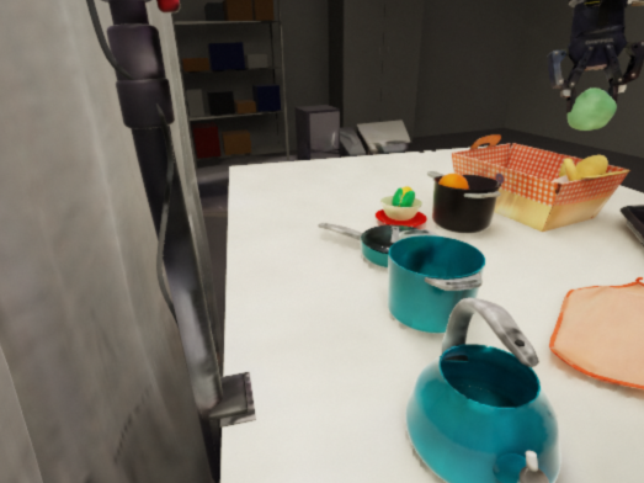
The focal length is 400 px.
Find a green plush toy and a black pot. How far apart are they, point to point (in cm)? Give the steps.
Green plush toy: pixel (591, 101), depth ≈ 66.6 cm
Black pot: pixel (462, 206), depth ≈ 70.8 cm
Gap across the image ≈ 26.1 cm
Depth gap = 70.8 − 66.6 = 4.2 cm
Total distance = √(gap across the image² + depth gap²) = √(26.1² + 4.2²) = 26.4 cm
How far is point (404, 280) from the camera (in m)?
0.47
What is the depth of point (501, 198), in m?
0.80
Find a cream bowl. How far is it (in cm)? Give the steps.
Pixel: (393, 212)
Opposite edges: (383, 207), (418, 210)
Size in the image = √((418 − 383)² + (210 − 207)²) = 35 px
Physical size ≈ 6.7 cm
Depth = focal length × physical size ÷ size in the image = 400 × 6.7 ÷ 35 = 76.6 cm
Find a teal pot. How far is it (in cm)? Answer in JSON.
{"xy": [416, 258], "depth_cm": 55.6}
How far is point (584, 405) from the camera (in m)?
0.38
